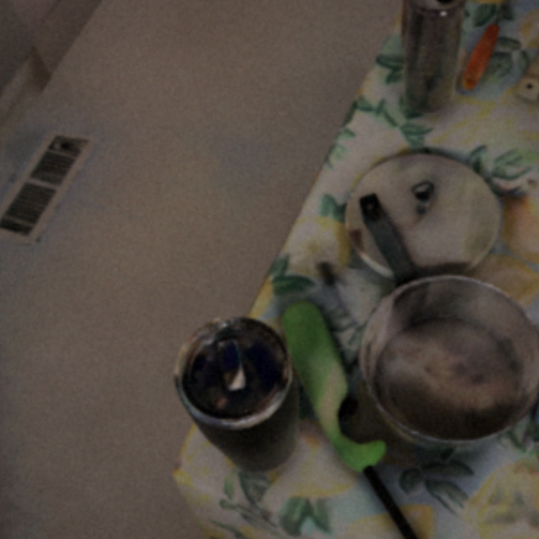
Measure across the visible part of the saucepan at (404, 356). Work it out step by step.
True size ≈ 14.2 cm
Opposite edges: (372, 400), (465, 277)
Apparent size = √((465 - 372)² + (400 - 277)²) = 154 px
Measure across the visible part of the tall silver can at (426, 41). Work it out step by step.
True size ≈ 5.5 cm
Opposite edges: (404, 40), (459, 43)
Apparent size = √((459 - 404)² + (43 - 40)²) = 55 px
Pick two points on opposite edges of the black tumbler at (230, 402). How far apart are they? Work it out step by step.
True size ≈ 8.2 cm
Opposite edges: (193, 421), (293, 371)
Apparent size = √((293 - 193)² + (421 - 371)²) = 112 px
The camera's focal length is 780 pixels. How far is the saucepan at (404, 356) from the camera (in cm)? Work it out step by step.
Depth = focal length × true size / apparent size = 780 × 14.2 / 154 = 71.9 cm
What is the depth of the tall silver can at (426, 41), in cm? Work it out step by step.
Depth = focal length × true size / apparent size = 780 × 5.5 / 55 = 78.0 cm
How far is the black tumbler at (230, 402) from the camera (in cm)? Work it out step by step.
Depth = focal length × true size / apparent size = 780 × 8.2 / 112 = 57.1 cm
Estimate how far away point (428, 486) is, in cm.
68.1
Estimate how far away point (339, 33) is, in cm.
200.7
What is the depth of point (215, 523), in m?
0.80
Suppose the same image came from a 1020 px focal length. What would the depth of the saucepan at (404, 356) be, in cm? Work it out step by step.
Depth = focal length × true size / apparent size = 1020 × 14.2 / 154 = 94.1 cm
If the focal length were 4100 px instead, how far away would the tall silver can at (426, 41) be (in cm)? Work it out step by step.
Depth = focal length × true size / apparent size = 4100 × 5.5 / 55 = 410.0 cm
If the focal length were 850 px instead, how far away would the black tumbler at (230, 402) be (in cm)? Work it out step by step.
Depth = focal length × true size / apparent size = 850 × 8.2 / 112 = 62.2 cm
